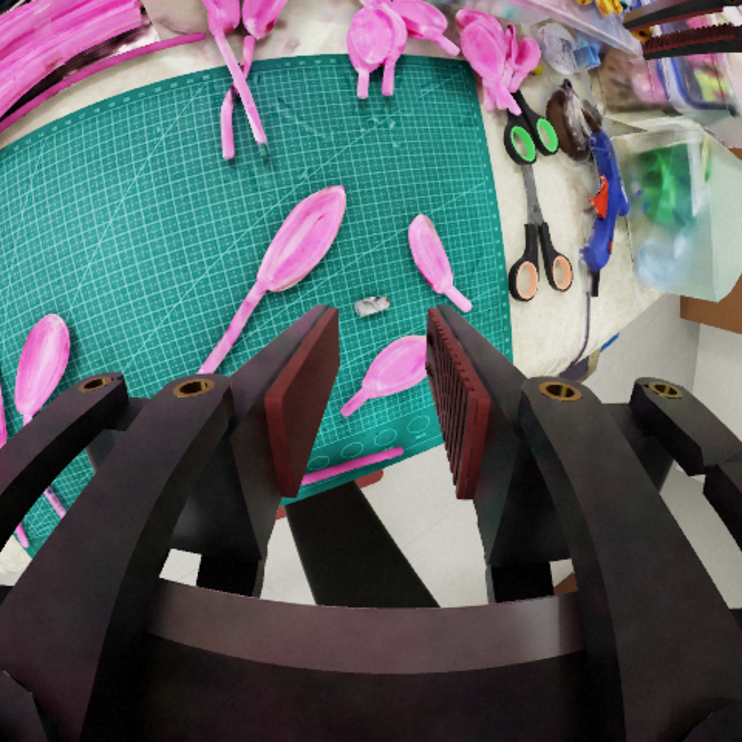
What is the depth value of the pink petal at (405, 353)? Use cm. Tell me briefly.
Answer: 25.0 centimetres from the camera.
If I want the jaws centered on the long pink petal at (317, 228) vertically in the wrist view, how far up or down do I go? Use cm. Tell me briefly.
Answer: Target offset 3.9 centimetres up.
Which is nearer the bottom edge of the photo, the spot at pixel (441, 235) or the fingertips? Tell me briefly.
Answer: The fingertips are closer to the bottom edge than the spot at pixel (441, 235).
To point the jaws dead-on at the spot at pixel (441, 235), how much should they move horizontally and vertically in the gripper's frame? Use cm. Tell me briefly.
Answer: Roughly 3.9 centimetres right and 3.4 centimetres up.
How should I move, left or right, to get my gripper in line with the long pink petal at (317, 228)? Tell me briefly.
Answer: I'd say left.
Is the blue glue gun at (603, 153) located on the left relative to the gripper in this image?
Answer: No
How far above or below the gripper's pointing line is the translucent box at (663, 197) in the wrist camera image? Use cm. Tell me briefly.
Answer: Go 10.1 centimetres up.
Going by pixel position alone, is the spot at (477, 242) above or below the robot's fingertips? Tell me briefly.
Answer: In the picture, the spot at (477, 242) is above the robot's fingertips.
